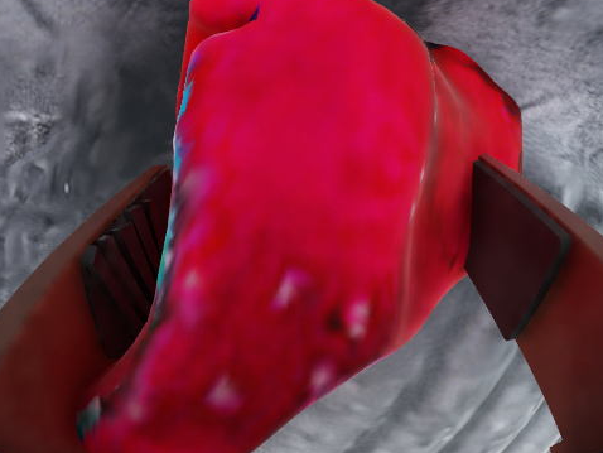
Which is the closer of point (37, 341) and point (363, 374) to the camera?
point (37, 341)

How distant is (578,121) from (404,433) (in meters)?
0.124

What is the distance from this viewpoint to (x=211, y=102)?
2.5cm

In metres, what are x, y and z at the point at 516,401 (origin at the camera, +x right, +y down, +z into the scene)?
(0.075, 0.065, 0.068)

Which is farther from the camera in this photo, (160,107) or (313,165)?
(160,107)

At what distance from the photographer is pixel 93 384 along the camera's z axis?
0.103 feet

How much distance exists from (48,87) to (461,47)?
11.8 centimetres

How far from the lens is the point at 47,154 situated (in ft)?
0.222

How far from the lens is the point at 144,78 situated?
6.8cm

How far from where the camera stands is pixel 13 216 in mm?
70

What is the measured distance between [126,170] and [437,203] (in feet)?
0.357

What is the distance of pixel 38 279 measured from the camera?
0.094 ft

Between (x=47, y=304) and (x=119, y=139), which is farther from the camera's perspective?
(x=119, y=139)

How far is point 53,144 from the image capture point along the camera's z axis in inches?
2.63

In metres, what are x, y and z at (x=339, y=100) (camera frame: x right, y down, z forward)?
(0.004, -0.012, 0.025)

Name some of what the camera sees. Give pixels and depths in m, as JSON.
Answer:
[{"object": "red garment", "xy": [260, 245], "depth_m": 0.028}]

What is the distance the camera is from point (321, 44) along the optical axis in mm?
23

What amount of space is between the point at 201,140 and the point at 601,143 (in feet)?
0.403
